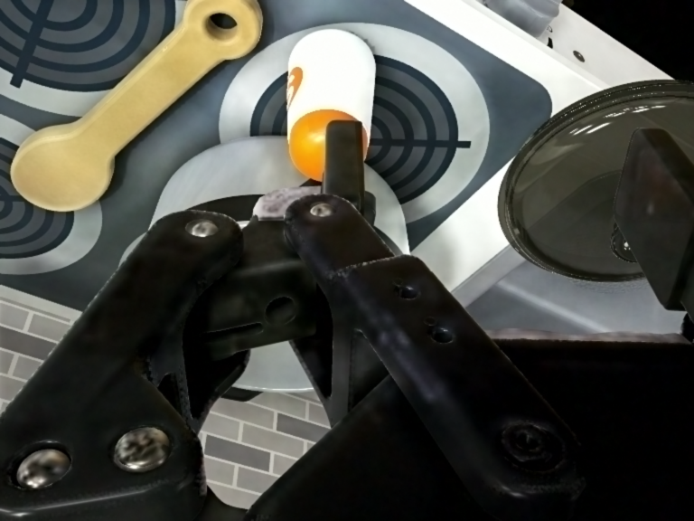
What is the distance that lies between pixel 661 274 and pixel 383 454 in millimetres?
85

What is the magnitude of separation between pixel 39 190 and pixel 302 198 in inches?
10.14

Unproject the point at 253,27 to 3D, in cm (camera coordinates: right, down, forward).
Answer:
(-3.4, -8.5, 27.7)

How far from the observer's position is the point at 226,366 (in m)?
0.124

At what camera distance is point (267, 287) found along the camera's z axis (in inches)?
4.72

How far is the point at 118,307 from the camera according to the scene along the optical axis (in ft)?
0.325

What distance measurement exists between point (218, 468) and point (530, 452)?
15.36 inches

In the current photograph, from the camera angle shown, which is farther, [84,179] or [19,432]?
[84,179]

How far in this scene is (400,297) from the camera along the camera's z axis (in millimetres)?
98

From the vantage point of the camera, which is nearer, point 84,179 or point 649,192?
point 649,192

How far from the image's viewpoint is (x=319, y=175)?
268 millimetres

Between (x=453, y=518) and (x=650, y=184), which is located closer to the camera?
(x=453, y=518)

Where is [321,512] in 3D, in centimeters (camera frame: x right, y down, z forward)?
(-0.3, 2.5, 7.5)

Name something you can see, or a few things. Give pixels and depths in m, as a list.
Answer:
- wooden spoon [38,165]: 0.332 m

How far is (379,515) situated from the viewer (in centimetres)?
7.5

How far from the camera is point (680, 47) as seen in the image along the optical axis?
2.398ft

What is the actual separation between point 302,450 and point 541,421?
0.416 metres

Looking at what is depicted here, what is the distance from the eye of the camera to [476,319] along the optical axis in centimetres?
48.7
